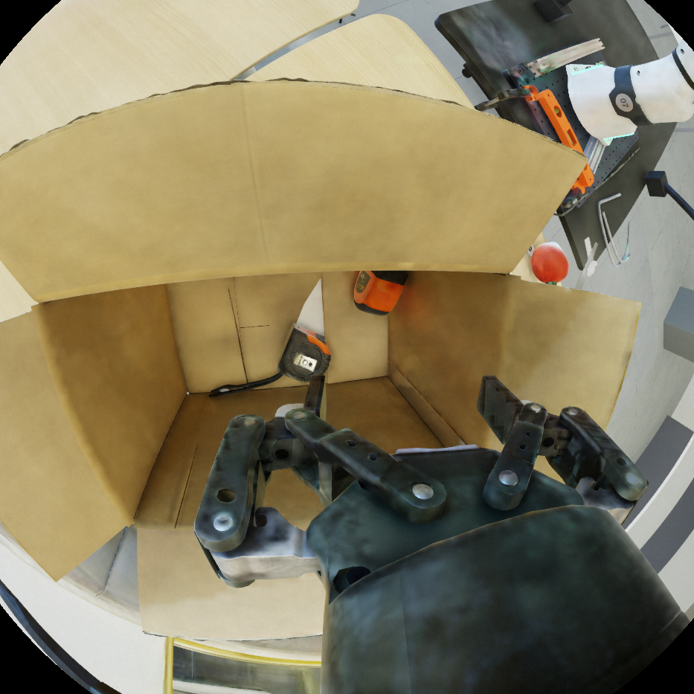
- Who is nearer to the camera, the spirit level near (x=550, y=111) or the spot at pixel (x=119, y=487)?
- The spot at pixel (x=119, y=487) is nearer.
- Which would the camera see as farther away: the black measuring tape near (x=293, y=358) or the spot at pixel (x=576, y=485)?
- The black measuring tape near (x=293, y=358) is further.
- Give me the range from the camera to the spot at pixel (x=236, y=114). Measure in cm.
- It's about 8.0 cm away.
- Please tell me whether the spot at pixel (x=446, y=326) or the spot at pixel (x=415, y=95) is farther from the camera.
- The spot at pixel (x=446, y=326) is further.
